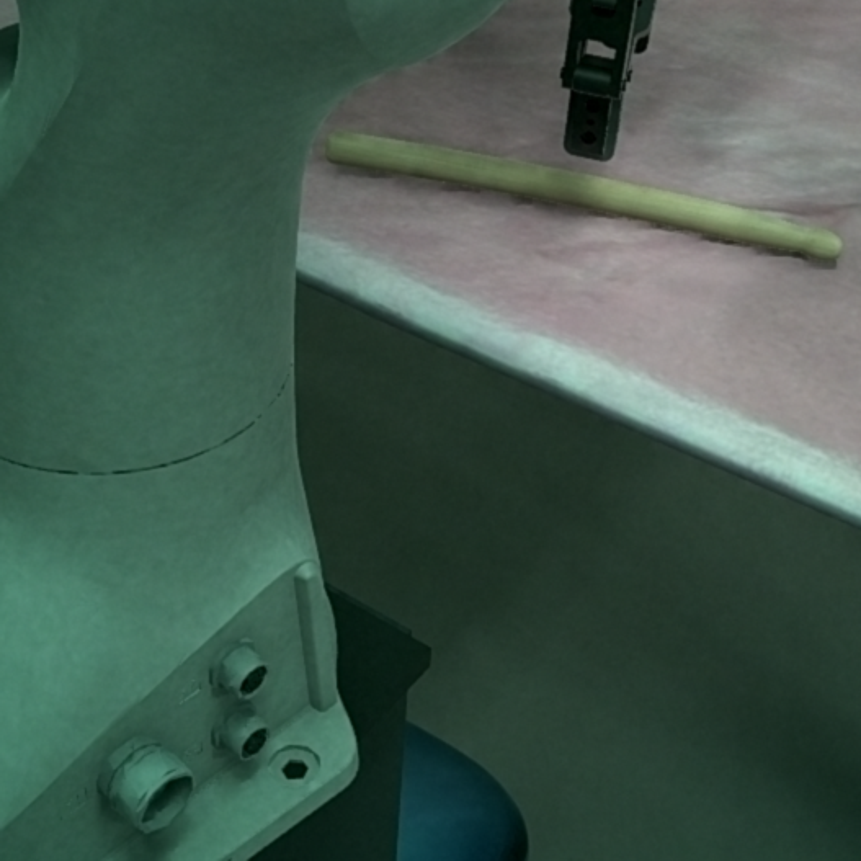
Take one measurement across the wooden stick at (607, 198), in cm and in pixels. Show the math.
True size ≈ 24.2 cm
Opposite edges: (325, 142), (842, 245)
Size in the image = √((842 - 325)² + (245 - 142)²) = 527 px
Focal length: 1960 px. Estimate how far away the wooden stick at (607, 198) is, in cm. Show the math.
Depth = focal length · true size / size in the image = 1960 · 24.2 / 527 = 90.0 cm
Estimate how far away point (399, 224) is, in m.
0.884
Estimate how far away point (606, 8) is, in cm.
78.0
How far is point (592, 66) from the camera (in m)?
0.790
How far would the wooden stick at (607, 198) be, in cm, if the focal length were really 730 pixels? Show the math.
Depth = focal length · true size / size in the image = 730 · 24.2 / 527 = 33.5 cm
